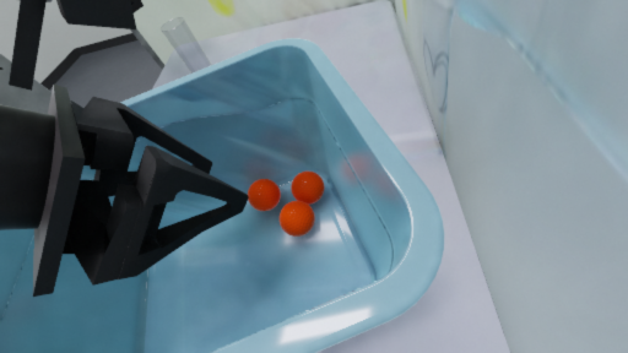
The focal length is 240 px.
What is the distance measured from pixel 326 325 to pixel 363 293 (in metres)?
0.018

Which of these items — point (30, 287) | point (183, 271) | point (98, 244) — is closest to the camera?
point (98, 244)

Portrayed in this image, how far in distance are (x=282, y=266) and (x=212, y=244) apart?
0.106 meters

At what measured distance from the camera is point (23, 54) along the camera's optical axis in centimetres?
9.5

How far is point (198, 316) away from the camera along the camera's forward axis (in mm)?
279

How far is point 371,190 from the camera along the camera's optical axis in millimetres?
164

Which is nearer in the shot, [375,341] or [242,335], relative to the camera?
[375,341]

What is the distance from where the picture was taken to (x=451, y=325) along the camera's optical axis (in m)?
0.230

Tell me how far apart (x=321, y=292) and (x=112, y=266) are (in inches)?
7.93

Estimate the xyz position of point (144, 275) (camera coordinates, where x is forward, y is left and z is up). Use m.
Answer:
(0.320, 0.223, -0.130)

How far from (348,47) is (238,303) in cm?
51.2

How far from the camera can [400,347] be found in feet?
0.751

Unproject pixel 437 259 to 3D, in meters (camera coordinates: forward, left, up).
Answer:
(0.097, -0.049, -0.033)

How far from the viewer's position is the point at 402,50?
47.3 cm

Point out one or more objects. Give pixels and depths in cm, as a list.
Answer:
- orange golf ball (292,223): 27.5 cm
- clear plastic tube (195,63): 47.8 cm

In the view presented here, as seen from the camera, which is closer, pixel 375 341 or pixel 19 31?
pixel 19 31

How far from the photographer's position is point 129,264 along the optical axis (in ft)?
0.391

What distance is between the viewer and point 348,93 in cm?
16.2
